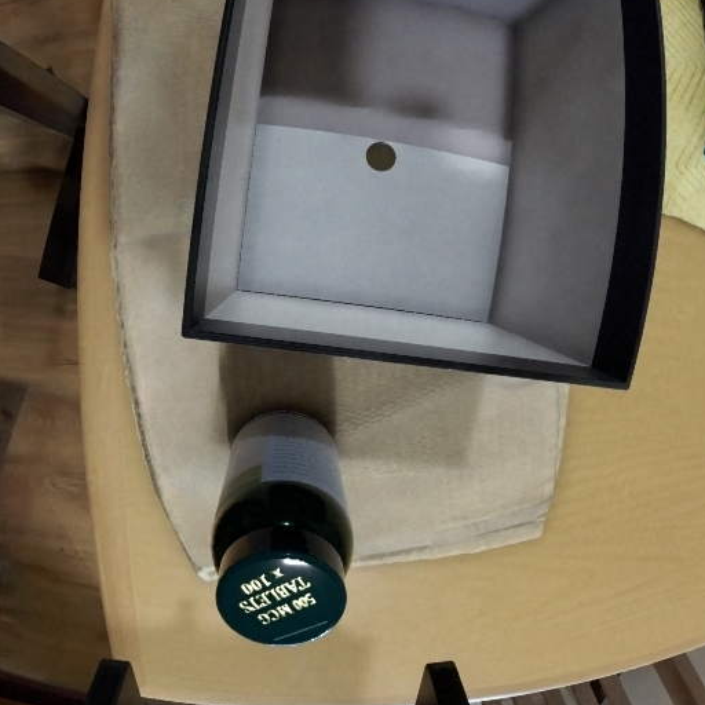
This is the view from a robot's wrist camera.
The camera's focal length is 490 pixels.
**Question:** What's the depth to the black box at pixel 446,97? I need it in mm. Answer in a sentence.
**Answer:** That's 200 mm.

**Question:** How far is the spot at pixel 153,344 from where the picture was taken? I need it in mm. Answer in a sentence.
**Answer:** That's 213 mm.

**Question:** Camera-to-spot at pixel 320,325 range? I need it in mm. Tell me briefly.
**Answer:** Looks like 142 mm.

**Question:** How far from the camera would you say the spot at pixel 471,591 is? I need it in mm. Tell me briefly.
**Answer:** 276 mm or so.

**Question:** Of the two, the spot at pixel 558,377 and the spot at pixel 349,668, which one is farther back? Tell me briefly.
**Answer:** Farther: the spot at pixel 349,668

